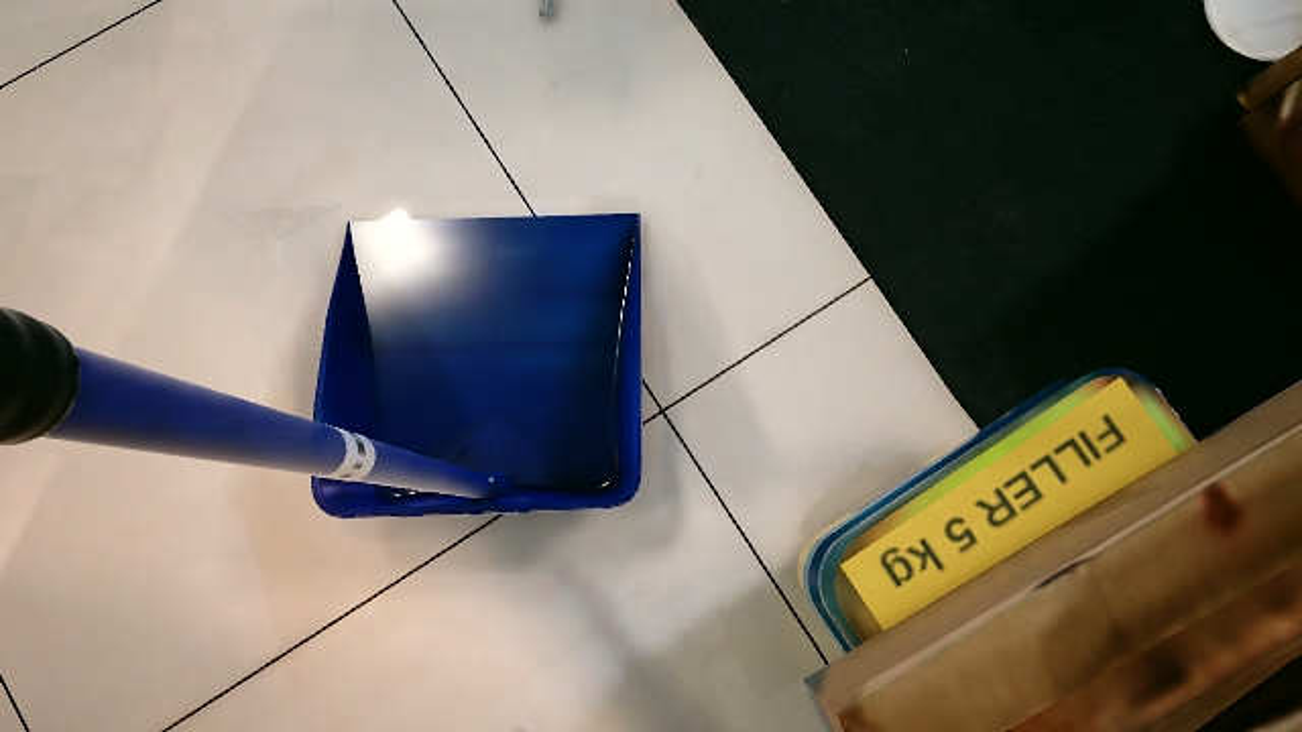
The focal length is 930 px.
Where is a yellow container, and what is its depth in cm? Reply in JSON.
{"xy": [861, 572], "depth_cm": 55.1}
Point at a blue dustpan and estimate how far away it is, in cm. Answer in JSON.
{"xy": [546, 342], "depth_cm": 84.4}
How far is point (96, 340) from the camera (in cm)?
84.0
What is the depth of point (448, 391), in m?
0.83
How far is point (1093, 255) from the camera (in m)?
0.87
